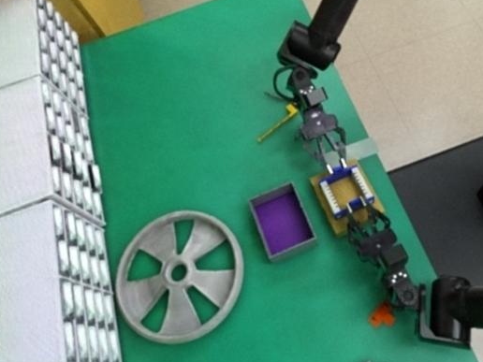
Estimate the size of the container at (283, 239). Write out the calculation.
Real span: about 16.1 cm
Edges: (268, 190), (295, 255)
Span in pixels = sqrt((295 - 268)^2 + (255 - 190)^2) = 70 px
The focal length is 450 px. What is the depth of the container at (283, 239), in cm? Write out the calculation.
Distance from the camera = focal length * real span / span in pixels = 450 * 16.1 / 70 = 103.5 cm
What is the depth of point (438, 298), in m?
0.869
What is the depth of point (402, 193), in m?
1.710
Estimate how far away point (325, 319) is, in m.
0.977
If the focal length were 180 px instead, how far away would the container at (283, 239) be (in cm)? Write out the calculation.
Distance from the camera = focal length * real span / span in pixels = 180 * 16.1 / 70 = 41.4 cm
